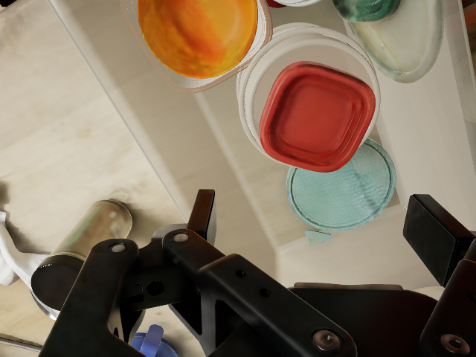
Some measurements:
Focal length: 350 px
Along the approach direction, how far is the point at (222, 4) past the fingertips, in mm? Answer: I'd say 122 mm.
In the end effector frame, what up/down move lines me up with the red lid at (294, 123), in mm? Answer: It's 18 mm up.
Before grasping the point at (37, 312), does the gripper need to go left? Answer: Yes
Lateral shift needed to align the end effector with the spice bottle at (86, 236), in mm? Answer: Around 165 mm left.
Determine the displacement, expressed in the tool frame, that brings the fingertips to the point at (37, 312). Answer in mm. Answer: It's 284 mm left, 245 mm down and 172 mm forward in the gripper's frame.
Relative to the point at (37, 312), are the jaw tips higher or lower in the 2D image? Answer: The jaw tips are higher in the 2D image.
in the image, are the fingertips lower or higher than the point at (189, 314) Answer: In the image, the fingertips appear higher than the point at (189, 314).
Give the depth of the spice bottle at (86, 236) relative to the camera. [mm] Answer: Depth: 301 mm.
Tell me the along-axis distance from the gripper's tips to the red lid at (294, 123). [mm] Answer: About 72 mm, forward only.
